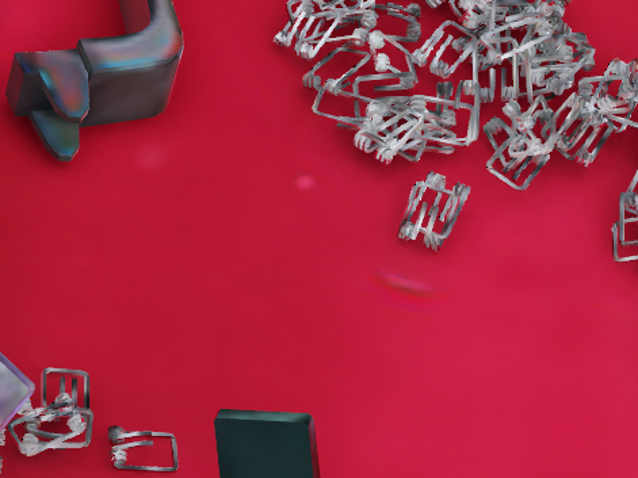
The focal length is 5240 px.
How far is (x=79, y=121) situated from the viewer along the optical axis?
115.0 cm

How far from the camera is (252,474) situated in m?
1.043

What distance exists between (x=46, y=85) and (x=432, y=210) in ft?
0.296

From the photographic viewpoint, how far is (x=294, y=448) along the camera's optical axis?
1.038 metres

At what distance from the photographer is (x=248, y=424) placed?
1.038 metres

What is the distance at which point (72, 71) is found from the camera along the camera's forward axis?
115.8cm

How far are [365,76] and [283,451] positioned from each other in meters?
0.168

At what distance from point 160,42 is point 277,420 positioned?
15.4 centimetres

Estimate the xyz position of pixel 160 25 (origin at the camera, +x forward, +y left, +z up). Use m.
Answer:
(1.169, 0.035, 0.048)

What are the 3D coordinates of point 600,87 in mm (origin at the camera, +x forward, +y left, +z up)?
(1194, -64, 35)

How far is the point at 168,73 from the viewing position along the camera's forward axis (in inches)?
45.93

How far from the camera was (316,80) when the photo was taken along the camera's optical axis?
118.8 cm

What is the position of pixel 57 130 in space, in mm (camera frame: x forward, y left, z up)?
(1163, 58, 24)

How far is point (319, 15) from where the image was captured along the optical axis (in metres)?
1.204

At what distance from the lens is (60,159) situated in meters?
1.160
